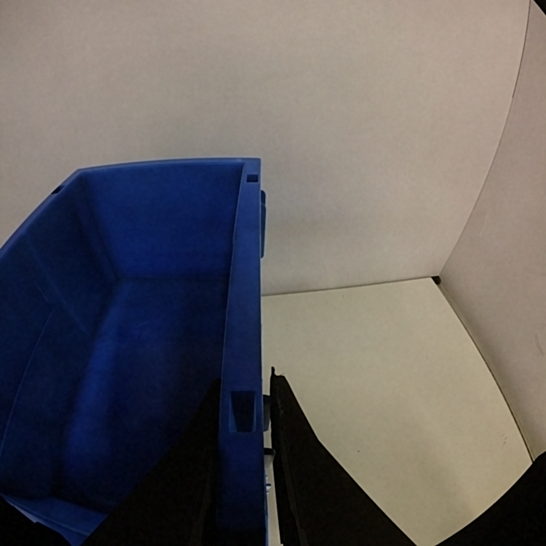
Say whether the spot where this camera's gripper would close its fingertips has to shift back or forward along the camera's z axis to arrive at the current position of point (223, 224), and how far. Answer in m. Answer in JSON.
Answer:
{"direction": "forward", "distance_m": 0.118}

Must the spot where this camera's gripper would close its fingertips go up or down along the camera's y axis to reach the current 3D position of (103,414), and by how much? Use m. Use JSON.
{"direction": "down", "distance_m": 0.052}

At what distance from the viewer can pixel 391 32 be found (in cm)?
25.1

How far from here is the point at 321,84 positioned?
0.299m

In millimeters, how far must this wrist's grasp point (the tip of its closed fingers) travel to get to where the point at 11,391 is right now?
137

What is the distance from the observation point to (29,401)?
0.360 ft

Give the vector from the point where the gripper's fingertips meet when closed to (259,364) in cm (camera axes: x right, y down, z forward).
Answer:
(0.5, -1.9, -2.0)

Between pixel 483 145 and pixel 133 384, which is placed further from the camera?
pixel 483 145

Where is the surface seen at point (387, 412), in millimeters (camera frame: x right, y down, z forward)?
(180, 220, 380)

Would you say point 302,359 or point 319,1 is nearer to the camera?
point 319,1

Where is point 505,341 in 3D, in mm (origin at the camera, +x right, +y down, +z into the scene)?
(475, 140, 428)

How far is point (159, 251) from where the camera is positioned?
231mm

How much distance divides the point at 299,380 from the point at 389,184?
1.148 feet

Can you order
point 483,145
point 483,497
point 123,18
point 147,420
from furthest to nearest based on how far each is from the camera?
point 483,145
point 483,497
point 123,18
point 147,420

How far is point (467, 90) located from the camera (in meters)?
0.312

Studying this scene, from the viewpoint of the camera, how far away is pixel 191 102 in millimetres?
289

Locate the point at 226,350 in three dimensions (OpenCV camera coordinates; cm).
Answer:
(-1.4, 2.3, 8.0)

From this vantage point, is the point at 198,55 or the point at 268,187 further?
the point at 268,187

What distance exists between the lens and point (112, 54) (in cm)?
22.1

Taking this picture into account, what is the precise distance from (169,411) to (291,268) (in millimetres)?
380

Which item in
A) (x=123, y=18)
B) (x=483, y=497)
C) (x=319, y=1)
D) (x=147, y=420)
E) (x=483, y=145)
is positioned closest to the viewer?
(x=147, y=420)

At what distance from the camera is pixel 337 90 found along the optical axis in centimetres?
30.7

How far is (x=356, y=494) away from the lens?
0.043m

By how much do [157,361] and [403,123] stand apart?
1.424 ft

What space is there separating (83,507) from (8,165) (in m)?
0.438

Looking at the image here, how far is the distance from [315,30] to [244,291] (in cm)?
33.8

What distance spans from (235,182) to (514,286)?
54.5 centimetres
